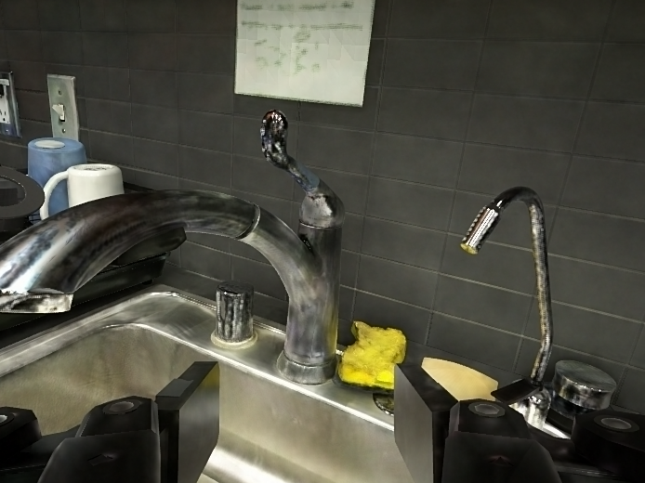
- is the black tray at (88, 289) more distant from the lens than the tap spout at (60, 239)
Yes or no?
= yes
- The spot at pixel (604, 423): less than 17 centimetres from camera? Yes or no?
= yes
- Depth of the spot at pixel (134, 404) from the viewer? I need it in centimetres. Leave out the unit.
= 7.4
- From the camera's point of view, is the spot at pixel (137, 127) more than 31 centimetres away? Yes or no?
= yes
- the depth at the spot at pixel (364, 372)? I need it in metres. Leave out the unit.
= 0.422
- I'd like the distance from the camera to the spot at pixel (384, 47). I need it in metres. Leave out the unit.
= 0.462
